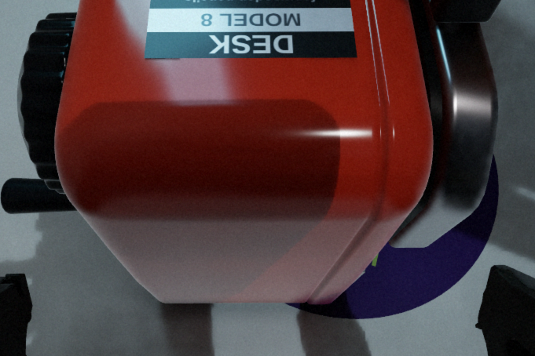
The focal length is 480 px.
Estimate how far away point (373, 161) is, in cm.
7.5
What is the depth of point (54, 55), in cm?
8.8
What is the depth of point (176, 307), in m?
0.172
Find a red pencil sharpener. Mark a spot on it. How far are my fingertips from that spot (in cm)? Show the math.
Where the fingertips would meet: at (253, 296), depth ≈ 9.5 cm
Red pencil sharpener: at (338, 142), depth ≈ 7.4 cm
Ahead = object depth - fingertip depth = 7.4 - 9.5 = -2.1 cm
Right of the fingertips ≈ 1.3 cm
Down from the fingertips ≈ -3.1 cm
Straight-line distance = √(ahead² + right² + down²) = √((-2.1)² + 1.3² + (-3.1)²) = 4.0 cm
